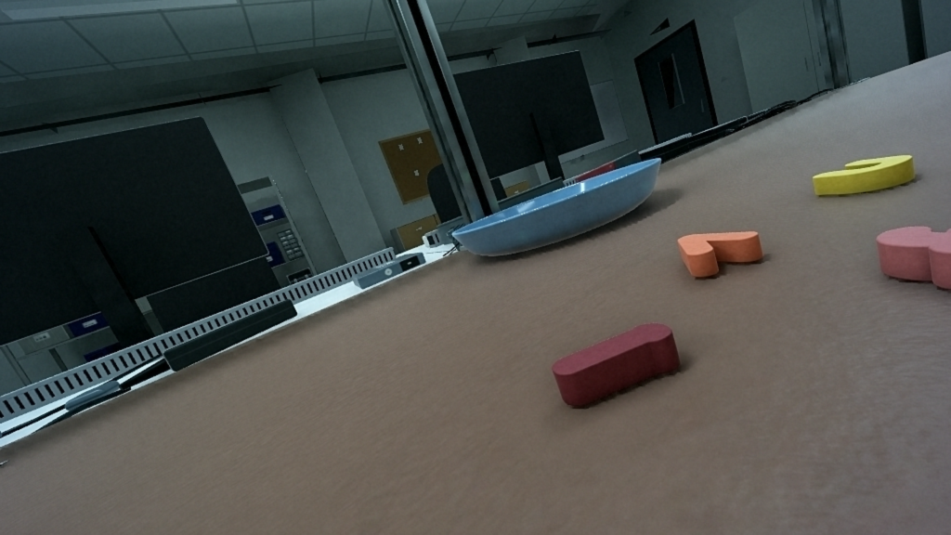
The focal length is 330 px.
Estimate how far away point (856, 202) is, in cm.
12.6
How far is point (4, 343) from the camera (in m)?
0.66
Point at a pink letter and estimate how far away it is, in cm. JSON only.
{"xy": [921, 252], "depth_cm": 7.0}
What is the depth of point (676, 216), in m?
0.20
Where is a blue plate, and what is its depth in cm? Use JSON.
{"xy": [495, 230], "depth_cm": 25.4}
